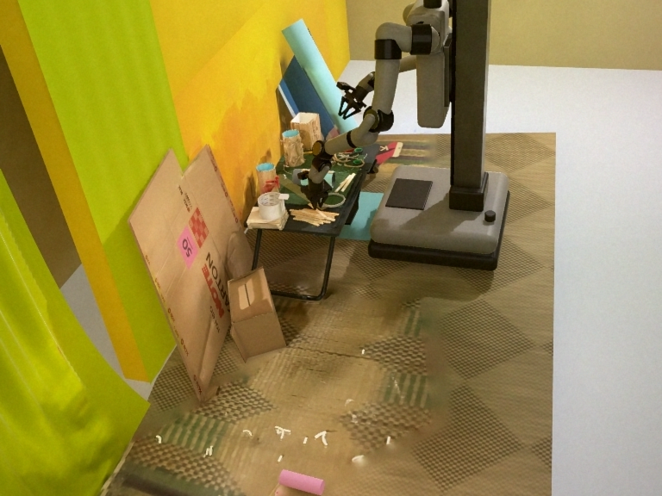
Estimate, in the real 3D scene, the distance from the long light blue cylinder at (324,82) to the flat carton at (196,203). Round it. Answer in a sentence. I get 1.1 metres.
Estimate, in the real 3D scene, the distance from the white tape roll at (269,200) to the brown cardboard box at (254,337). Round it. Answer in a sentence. I get 0.6 metres.
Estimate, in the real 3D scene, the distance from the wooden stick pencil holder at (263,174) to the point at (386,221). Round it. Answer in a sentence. I get 0.5 metres.
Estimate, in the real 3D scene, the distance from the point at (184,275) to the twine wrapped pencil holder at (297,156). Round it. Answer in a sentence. I get 0.9 metres.
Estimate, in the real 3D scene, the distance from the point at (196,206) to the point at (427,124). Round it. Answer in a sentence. I get 0.9 metres.
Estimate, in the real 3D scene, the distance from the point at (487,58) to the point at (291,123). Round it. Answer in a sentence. I get 1.0 metres.
